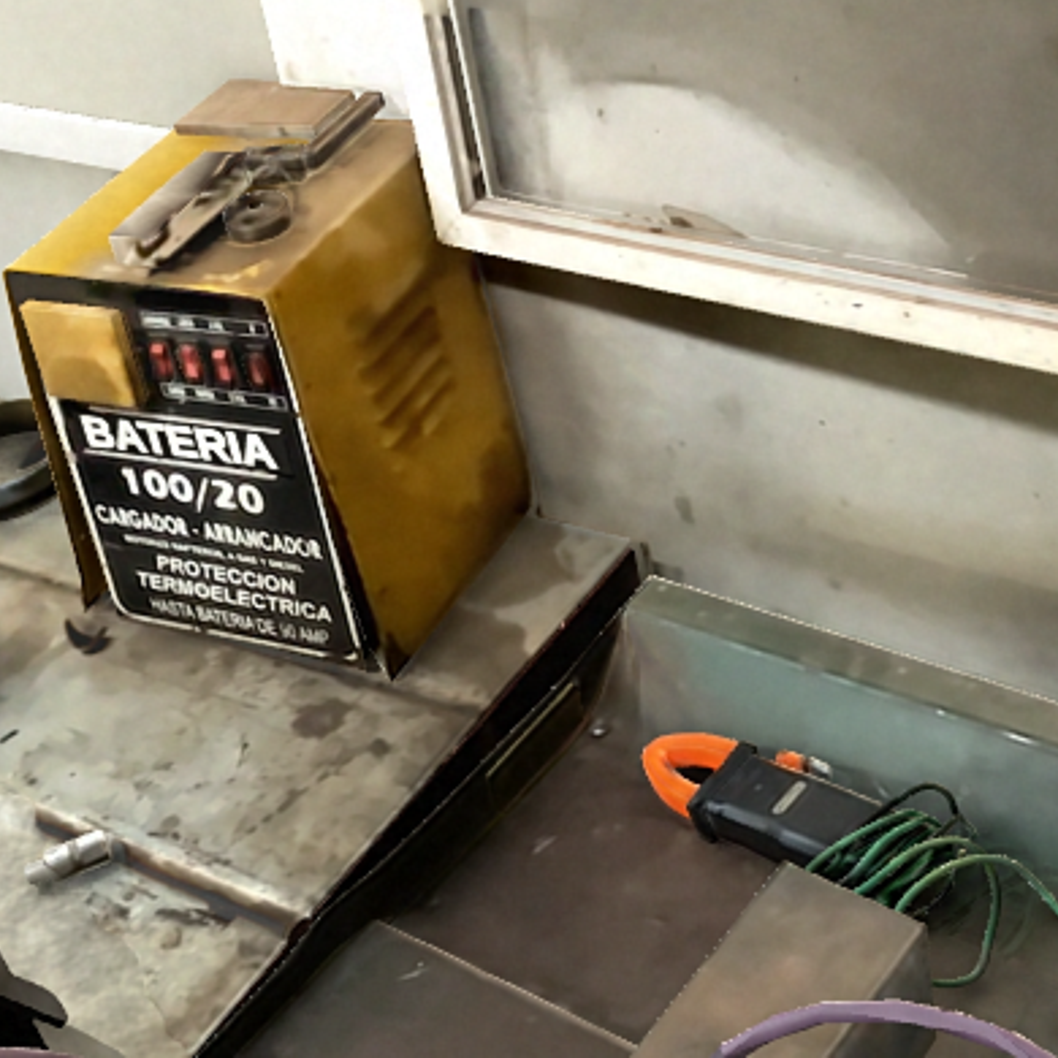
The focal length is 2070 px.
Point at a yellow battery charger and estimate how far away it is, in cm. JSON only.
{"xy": [248, 421], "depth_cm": 120.5}
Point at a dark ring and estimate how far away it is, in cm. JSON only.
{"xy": [12, 505], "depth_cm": 150.5}
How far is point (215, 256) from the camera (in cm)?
119.1
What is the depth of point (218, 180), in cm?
123.5
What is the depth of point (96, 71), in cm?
149.9
